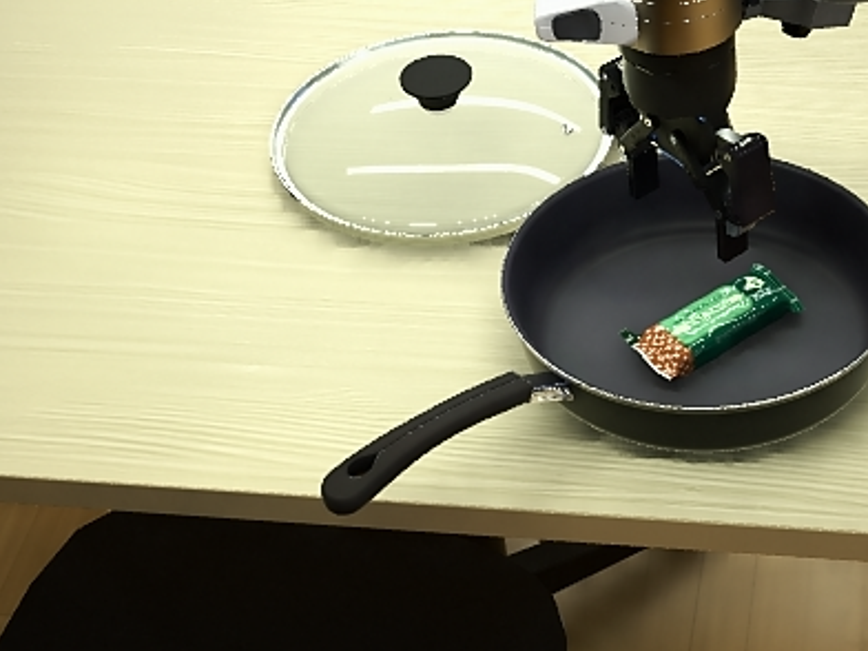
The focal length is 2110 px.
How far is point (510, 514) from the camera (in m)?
1.39
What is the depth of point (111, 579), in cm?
169.8
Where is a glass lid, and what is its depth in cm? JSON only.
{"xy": [410, 171], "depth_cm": 161.8}
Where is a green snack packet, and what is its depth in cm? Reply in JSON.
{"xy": [674, 339], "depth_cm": 145.9}
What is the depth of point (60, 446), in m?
1.46
